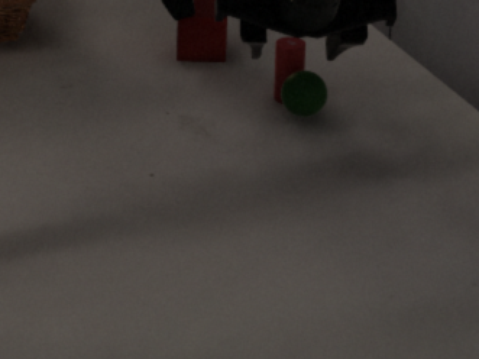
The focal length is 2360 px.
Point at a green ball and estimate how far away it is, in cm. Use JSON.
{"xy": [311, 87], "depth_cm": 223.5}
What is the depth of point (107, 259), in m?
2.013
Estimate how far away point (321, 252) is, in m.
2.027
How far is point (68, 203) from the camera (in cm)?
210.3
